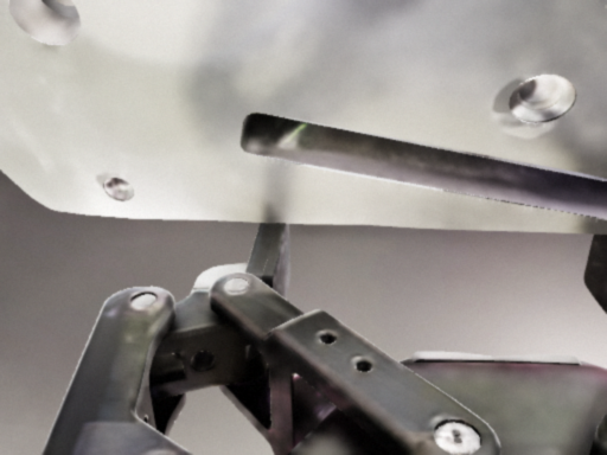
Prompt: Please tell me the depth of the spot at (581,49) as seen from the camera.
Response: 11.3 centimeters

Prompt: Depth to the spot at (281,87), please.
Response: 12.3 centimeters

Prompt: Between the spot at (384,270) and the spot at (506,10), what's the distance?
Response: 10.9 centimeters

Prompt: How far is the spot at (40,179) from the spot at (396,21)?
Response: 9.5 centimeters

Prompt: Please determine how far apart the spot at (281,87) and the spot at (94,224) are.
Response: 9.9 centimeters

